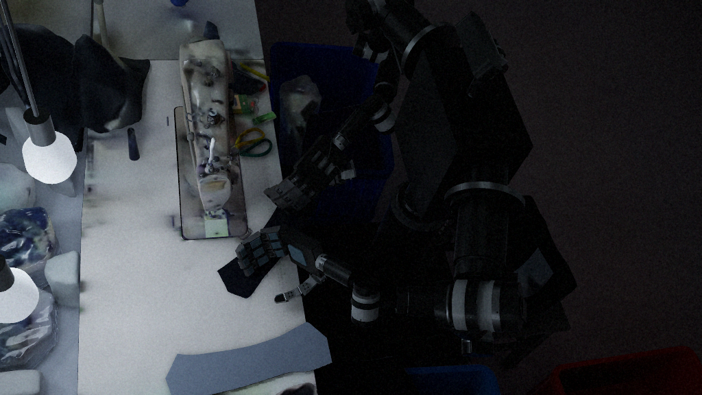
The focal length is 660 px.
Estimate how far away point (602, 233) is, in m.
3.060
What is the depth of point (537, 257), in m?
2.140
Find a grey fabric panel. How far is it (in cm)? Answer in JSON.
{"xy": [277, 358], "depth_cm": 166.5}
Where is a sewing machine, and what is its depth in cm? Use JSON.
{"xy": [221, 192], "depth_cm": 172.2}
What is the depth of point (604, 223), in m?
3.095
